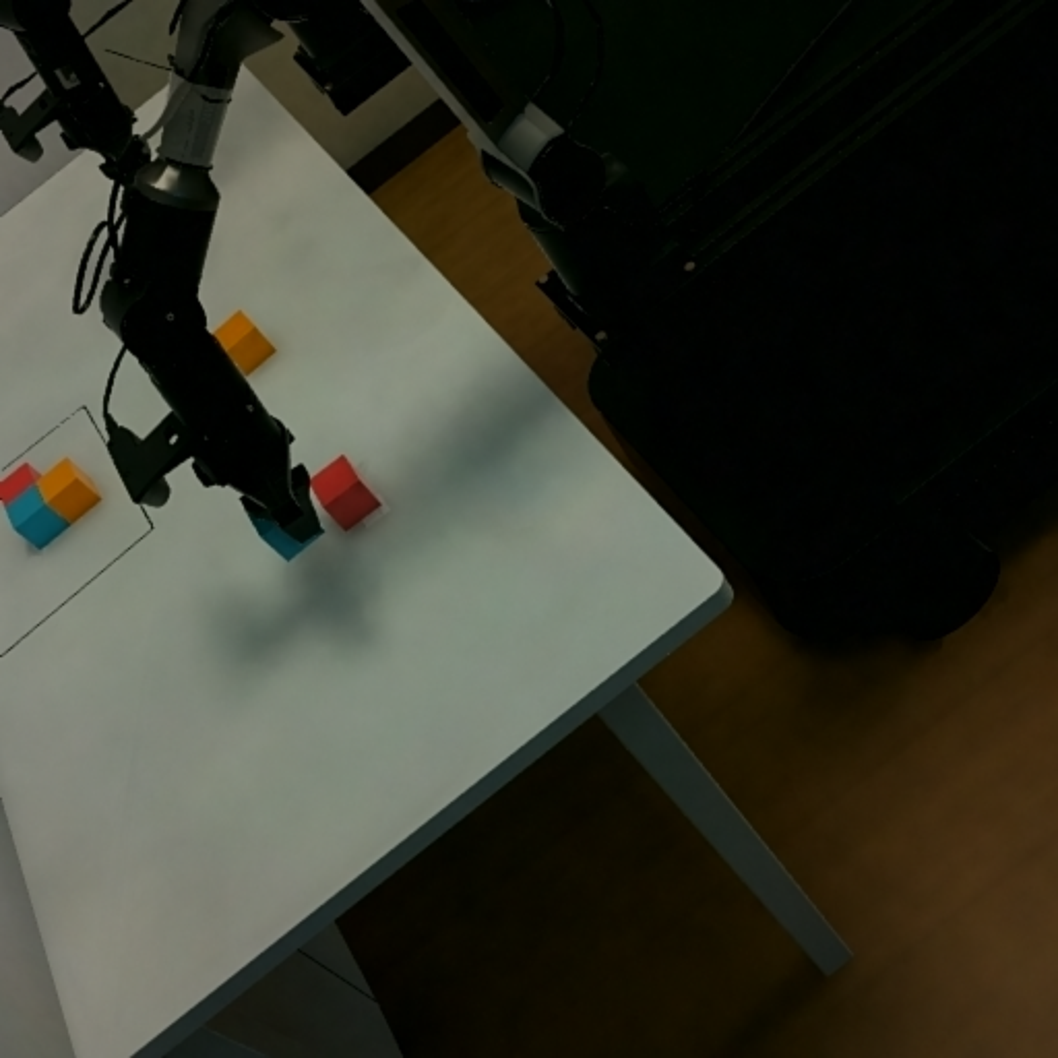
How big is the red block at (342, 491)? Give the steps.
Actual size ~ 5.6 cm
Edge pixels: (324, 467), (363, 518)
Size in the image = sqrt((363 - 324)**2 + (518 - 467)**2) = 64 px
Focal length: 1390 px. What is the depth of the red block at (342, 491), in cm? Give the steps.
Distance = focal length * actual size / size in the image = 1390 * 5.6 / 64 = 121.6 cm
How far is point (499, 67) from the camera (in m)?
1.010
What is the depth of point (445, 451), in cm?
122.5
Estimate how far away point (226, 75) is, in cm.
89.9
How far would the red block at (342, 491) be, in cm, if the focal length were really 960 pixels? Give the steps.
Distance = focal length * actual size / size in the image = 960 * 5.6 / 64 = 84.0 cm
